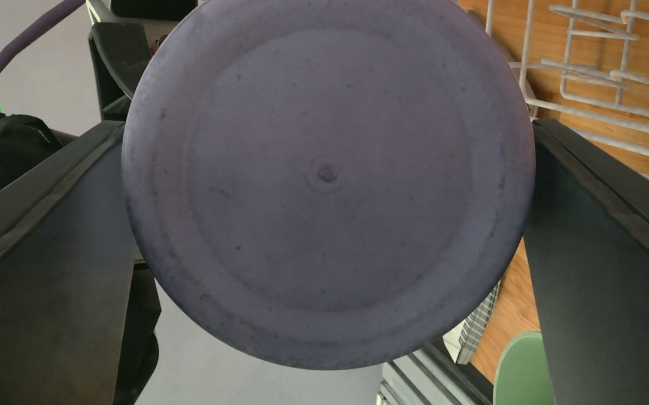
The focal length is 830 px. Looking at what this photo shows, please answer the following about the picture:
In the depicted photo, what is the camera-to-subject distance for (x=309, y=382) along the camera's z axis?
2.987 ft

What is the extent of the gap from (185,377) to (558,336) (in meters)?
0.774

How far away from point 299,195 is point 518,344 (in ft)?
1.084

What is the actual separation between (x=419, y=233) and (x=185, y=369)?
2.537 feet

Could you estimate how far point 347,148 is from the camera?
0.121 meters

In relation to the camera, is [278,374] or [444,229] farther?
[278,374]

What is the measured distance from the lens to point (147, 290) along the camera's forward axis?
44.5cm

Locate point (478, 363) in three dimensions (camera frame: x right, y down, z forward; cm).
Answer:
(13.4, 14.0, 72.7)

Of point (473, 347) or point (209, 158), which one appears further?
point (473, 347)

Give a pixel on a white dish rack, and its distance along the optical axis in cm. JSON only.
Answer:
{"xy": [581, 69], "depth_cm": 44.7}

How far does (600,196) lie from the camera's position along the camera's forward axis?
0.107 meters

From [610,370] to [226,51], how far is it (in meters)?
0.067

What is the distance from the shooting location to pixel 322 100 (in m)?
0.120

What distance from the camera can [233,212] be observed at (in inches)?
4.82

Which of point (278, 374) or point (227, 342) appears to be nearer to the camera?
point (227, 342)

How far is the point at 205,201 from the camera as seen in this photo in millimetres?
122

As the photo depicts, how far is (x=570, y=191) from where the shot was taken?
118 millimetres

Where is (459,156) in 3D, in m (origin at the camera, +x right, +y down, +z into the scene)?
(0.020, -0.007, 0.122)

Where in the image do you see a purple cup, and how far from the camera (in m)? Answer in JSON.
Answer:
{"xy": [411, 135], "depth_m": 0.121}
